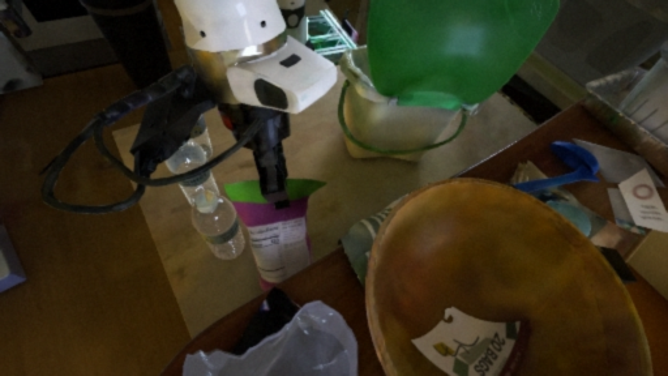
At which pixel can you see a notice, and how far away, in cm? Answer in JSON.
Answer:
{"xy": [650, 212], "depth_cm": 53.8}

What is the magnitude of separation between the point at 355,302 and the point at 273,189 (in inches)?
7.82

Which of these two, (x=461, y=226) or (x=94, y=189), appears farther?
(x=94, y=189)

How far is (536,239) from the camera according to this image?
369 mm

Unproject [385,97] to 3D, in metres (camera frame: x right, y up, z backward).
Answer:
(0.089, 0.157, -0.500)

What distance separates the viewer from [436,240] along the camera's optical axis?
40.9 cm

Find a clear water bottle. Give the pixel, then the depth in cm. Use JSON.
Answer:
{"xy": [221, 233], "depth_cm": 43.0}

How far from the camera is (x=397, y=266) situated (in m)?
0.384

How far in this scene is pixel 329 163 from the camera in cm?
69.8

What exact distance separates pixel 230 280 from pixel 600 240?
25.80 inches

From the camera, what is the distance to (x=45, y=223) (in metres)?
1.368

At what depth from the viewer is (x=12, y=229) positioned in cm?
133.5

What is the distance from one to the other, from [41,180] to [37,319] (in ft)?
2.289

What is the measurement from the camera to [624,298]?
302mm

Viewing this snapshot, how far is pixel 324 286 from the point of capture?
400mm

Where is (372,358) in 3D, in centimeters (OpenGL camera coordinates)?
(4.9, -21.5, -36.4)

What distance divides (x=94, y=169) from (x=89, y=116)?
391 millimetres

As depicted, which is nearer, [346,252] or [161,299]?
[346,252]
